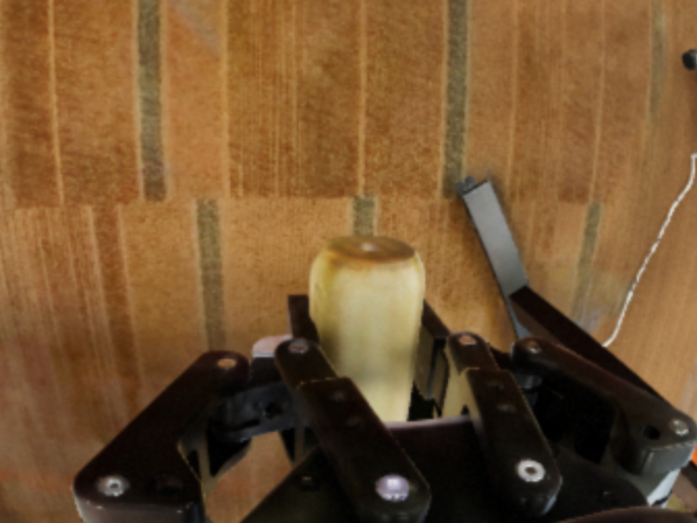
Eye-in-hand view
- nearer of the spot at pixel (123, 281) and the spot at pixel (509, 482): the spot at pixel (509, 482)
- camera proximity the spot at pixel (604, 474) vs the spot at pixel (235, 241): the spot at pixel (604, 474)
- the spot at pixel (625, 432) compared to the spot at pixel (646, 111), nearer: the spot at pixel (625, 432)
